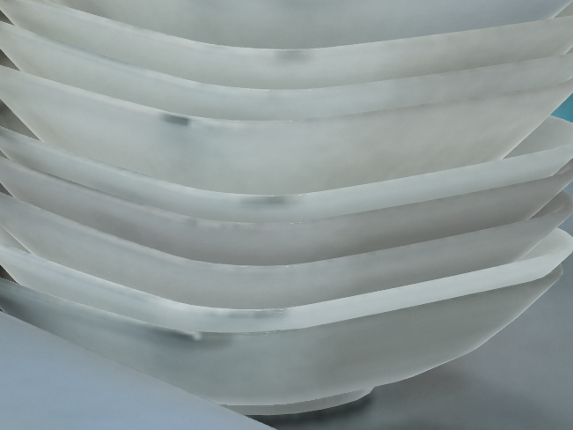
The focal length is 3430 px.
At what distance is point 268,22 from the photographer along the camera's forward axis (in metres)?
0.892

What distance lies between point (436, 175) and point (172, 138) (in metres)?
0.074

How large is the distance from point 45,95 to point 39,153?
0.019 m

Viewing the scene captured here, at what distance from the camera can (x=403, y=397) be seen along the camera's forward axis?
3.247 ft

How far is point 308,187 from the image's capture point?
3.015 ft

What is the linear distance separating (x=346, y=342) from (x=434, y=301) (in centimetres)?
2.9

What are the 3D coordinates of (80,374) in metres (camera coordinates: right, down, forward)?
(-0.055, 0.043, 0.918)

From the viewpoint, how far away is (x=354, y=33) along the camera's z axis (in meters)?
0.909

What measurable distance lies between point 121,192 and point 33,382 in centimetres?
5.9

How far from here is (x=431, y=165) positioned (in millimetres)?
944

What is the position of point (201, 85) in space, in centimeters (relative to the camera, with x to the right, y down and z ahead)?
(-2.2, -3.3, 89.1)

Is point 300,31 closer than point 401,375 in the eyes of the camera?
Yes

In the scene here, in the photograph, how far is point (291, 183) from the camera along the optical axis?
3.001 feet

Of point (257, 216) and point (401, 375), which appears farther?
point (401, 375)

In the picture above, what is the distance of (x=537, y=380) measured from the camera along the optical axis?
101.1 centimetres

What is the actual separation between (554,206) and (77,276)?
0.142m

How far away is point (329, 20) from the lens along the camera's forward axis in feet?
2.946

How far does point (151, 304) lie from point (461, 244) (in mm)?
89

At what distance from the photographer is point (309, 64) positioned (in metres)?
0.889

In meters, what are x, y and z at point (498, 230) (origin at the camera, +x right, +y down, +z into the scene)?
(0.059, 0.004, 0.949)
